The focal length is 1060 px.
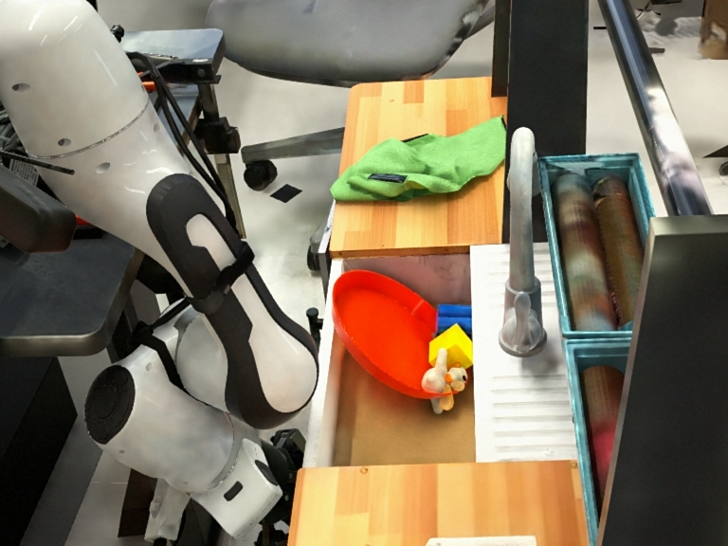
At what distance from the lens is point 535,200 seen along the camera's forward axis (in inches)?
46.11

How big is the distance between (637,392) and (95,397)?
2.199ft

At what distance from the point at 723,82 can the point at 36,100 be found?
2.152m

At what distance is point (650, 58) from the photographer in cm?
48.9

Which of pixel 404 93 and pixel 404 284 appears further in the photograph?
pixel 404 93

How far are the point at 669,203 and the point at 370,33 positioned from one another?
1.453m

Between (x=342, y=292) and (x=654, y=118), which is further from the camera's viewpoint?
(x=342, y=292)

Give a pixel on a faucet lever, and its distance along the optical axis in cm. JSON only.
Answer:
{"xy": [519, 306], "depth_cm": 97.9}

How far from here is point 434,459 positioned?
1.089m

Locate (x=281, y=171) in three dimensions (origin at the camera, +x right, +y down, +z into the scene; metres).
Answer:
(-0.191, -0.235, 2.451)

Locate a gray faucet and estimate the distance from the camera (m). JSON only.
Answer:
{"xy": [520, 255], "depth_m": 1.000}

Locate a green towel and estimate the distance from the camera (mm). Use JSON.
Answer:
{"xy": [379, 169], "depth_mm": 1305}

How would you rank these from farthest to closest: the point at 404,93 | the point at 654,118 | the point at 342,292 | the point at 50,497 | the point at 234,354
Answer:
the point at 50,497
the point at 404,93
the point at 342,292
the point at 234,354
the point at 654,118

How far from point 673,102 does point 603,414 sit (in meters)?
1.932

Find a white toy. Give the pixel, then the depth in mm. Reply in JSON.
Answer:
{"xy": [433, 377], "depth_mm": 1117}

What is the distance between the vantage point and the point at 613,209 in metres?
0.981

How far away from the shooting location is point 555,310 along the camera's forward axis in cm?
111.4

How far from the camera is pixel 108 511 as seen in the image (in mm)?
1700

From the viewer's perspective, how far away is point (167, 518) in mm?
1097

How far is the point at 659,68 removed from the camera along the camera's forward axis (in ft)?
8.846

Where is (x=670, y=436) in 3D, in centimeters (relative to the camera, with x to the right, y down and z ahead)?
(12.4, 6.6, 42.4)

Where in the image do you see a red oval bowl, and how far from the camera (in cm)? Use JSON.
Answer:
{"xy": [368, 305], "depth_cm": 120.6}
